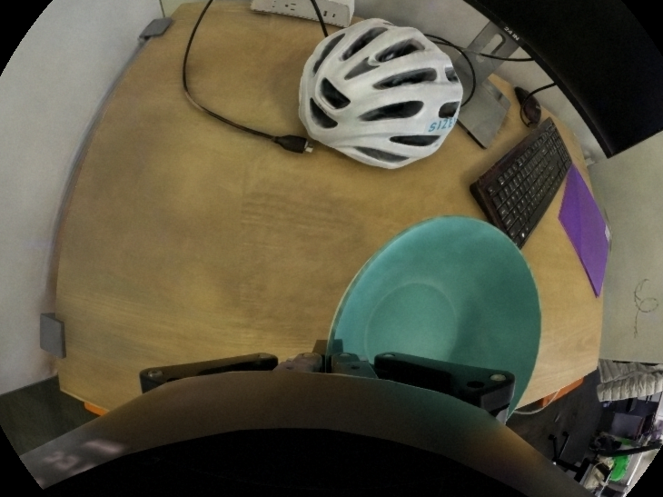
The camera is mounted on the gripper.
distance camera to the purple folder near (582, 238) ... 42.3 centimeters
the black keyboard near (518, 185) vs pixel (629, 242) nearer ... the black keyboard near (518, 185)
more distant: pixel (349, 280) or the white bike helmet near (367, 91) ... pixel (349, 280)
